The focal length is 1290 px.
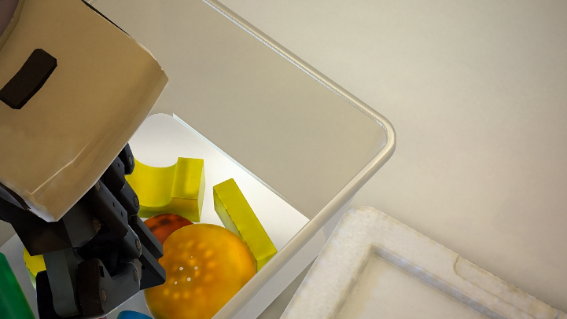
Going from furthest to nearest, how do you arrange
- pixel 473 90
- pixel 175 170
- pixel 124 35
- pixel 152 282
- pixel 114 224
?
pixel 473 90
pixel 175 170
pixel 152 282
pixel 114 224
pixel 124 35

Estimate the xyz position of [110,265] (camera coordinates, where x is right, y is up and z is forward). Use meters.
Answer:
(-0.075, -0.046, 0.564)

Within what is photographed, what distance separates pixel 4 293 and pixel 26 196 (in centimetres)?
35.5

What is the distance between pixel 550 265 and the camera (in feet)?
2.605

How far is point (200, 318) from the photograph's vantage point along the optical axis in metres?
0.748

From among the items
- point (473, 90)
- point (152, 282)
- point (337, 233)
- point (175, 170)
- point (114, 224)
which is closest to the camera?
point (114, 224)

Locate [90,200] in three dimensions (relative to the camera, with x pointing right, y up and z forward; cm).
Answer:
(-7.9, -1.7, 52.9)

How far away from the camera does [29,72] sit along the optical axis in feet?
1.368

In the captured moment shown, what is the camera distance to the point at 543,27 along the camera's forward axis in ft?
2.934

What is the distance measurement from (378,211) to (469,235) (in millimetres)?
78

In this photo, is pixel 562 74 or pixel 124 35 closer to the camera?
pixel 124 35

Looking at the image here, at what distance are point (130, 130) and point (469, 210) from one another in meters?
0.429

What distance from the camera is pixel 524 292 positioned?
0.749 metres

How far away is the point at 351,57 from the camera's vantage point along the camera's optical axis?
34.62 inches

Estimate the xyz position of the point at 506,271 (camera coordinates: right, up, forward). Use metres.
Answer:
(0.137, -0.069, 0.792)

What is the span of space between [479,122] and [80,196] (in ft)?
1.560

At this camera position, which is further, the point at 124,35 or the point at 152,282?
the point at 152,282

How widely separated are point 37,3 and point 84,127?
48 millimetres

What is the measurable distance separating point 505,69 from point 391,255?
0.642 feet

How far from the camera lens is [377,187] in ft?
2.702

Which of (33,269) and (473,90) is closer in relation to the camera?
(33,269)

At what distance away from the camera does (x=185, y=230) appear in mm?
771

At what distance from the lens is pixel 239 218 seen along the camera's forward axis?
77.5cm
